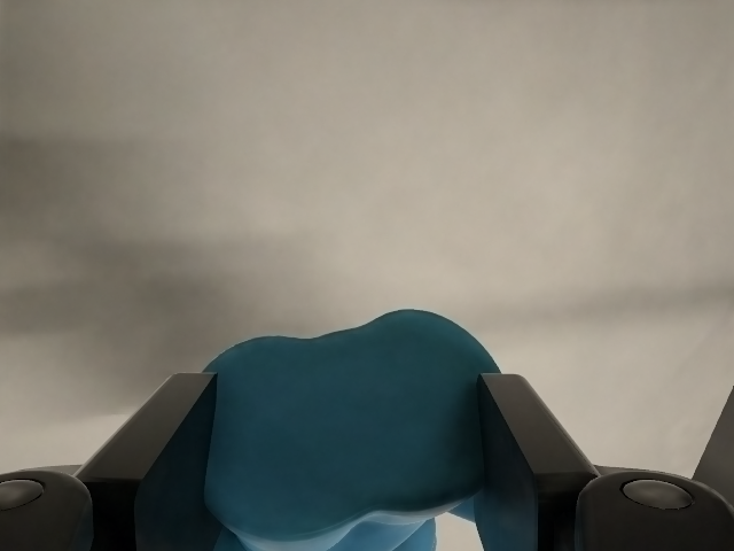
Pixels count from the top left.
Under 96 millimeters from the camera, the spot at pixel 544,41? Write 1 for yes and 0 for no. 0
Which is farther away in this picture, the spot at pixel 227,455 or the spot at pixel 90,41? I think the spot at pixel 90,41.
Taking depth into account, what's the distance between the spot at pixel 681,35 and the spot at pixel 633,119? About 30 millimeters.
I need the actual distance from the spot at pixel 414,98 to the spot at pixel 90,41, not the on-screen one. Around 89 millimeters, point to point.
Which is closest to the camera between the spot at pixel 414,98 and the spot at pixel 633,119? Going with the spot at pixel 414,98.
